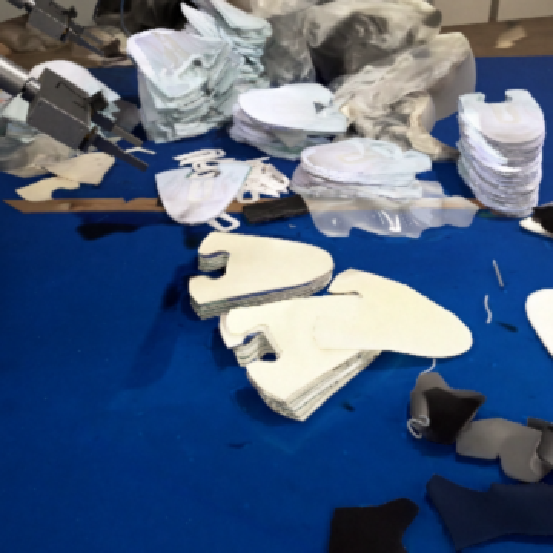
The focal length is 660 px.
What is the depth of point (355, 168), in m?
1.843
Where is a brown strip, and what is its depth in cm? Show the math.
Location: (103, 203)
Opposite edges: (12, 206), (154, 204)
Size in pixels = √((154 - 12)² + (206 - 204)²) = 142 px
Physical size ≈ 41.3 cm
Depth = focal length × physical size / size in pixels = 660 × 41.3 / 142 = 192.0 cm
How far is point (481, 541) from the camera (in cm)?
99.0
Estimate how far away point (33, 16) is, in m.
1.567
